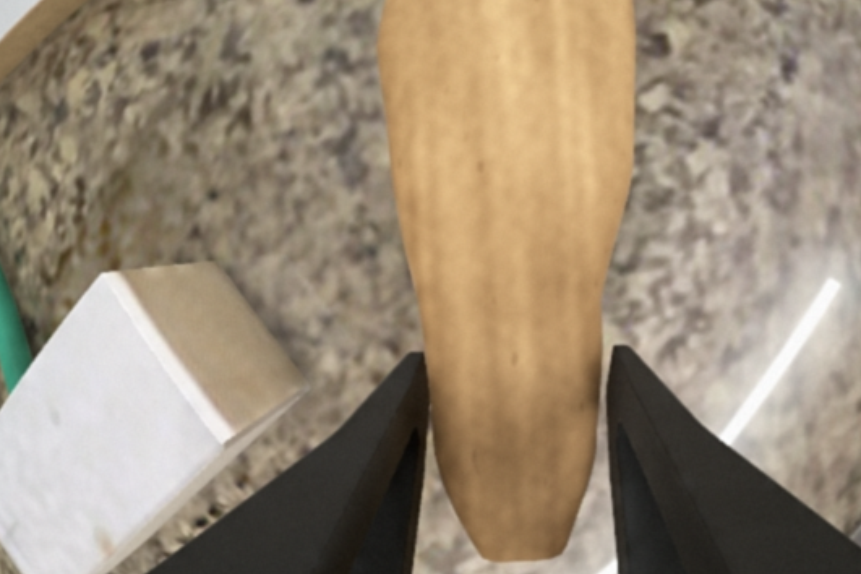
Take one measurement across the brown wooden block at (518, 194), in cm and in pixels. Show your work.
Real size ≈ 4.1 cm
Edges: (394, 194), (627, 194)
Size in the image = 627 - 394 = 233 px
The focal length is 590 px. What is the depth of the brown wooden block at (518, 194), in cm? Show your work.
Distance = focal length · real size / size in the image = 590 · 4.1 / 233 = 10.4 cm
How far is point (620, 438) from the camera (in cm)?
10.2
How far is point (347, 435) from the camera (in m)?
0.080
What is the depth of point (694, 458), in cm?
6.9
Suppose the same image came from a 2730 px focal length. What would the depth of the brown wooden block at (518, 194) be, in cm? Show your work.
Distance = focal length · real size / size in the image = 2730 · 4.1 / 233 = 48.0 cm
